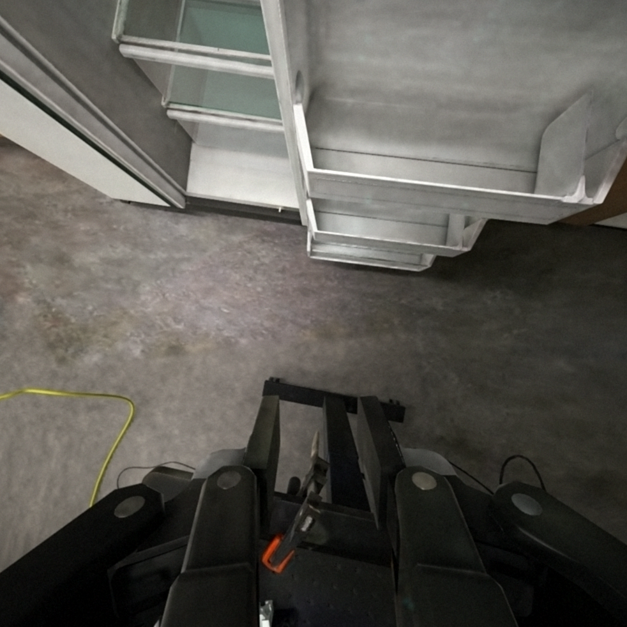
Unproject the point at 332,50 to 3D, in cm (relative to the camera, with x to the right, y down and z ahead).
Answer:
(2.6, -36.0, 39.9)

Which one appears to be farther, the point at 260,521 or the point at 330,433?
the point at 330,433

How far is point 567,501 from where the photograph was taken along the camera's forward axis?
1.34m

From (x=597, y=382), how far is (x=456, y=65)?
5.073 feet

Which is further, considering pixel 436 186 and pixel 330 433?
pixel 330 433

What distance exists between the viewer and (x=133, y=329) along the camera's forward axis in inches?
53.79

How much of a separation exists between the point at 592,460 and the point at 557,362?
45.4 cm

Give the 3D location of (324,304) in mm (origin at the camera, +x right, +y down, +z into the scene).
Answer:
(47, -44, 1350)

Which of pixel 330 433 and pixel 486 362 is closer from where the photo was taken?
pixel 330 433

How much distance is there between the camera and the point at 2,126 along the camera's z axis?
0.75 metres

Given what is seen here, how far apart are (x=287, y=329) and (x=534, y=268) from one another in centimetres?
113.8

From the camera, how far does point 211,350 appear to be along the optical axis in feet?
4.46

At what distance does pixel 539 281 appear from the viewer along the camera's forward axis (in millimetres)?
1332

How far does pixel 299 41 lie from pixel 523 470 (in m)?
1.71

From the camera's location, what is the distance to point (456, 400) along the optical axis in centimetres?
134.2

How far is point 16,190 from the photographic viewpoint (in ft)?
4.50

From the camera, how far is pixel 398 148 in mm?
470
